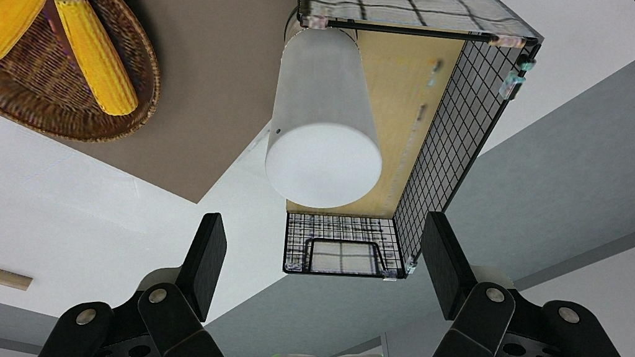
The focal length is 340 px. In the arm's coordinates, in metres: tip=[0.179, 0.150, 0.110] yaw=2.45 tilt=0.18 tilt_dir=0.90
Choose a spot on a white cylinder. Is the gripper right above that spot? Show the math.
White cylinder: pixel (319, 98)
Going straight down, the gripper lands at: (322, 168)
Offset right in the picture ≈ -0.001 m
Offset up in the picture ≈ 0.029 m
Picture right, in the arm's axes = (cos(yaw), sin(yaw)) = (cos(2.45), sin(2.45)) = (-0.770, 0.638)
Picture up, in the arm's axes = (-sin(yaw), cos(yaw)) = (-0.638, -0.770)
Move = offset right × picture right + offset up × picture up = -0.001 × (-0.770, 0.638) + 0.029 × (-0.638, -0.770) = (-0.018, -0.023) m
New position = tip + move = (0.179, 0.150) + (-0.018, -0.023) = (0.161, 0.127) m
Length of the move = √((-0.018)² + (-0.023)²) = 0.029 m
Lined up (within 0.02 m)? 0.029 ≥ 0.02, so no
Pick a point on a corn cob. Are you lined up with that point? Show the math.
Corn cob: pixel (107, 90)
Going straight down, the gripper lands at: (322, 168)
Offset right in the picture ≈ -0.282 m
Offset up in the picture ≈ -0.113 m, ignoring height (the point only appears above the landing spot because of the viewpoint)
Picture right, in the arm's axes = (cos(yaw), sin(yaw)) = (cos(2.45), sin(2.45)) = (-0.770, 0.638)
Picture up, in the arm's axes = (-sin(yaw), cos(yaw)) = (-0.638, -0.770)
Move = offset right × picture right + offset up × picture up = -0.282 × (-0.770, 0.638) + (-0.113) × (-0.638, -0.770) = (0.289, -0.093) m
New position = tip + move = (0.179, 0.150) + (0.289, -0.093) = (0.468, 0.057) m
Length of the move = √(0.289² + (-0.093)²) = 0.304 m
Lined up (within 0.02 m)? 0.304 ≥ 0.02, so no
